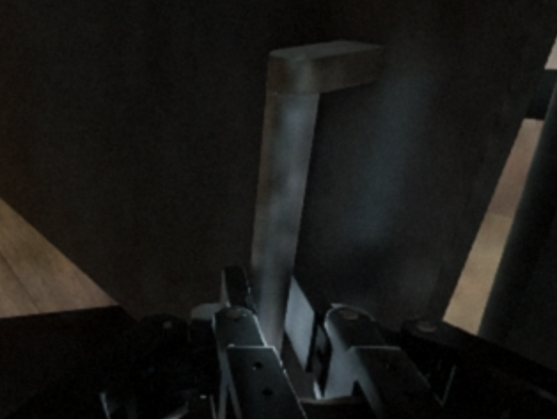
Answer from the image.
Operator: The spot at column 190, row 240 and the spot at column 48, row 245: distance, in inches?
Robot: Around 27.1 in
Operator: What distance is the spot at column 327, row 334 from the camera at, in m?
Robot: Around 0.130 m
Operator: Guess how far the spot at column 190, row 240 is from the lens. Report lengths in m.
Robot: Around 0.231 m
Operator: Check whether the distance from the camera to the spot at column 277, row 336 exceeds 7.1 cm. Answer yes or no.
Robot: Yes
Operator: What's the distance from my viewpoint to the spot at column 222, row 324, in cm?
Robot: Around 11.8 cm
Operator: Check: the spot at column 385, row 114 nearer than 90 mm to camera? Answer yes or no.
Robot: No
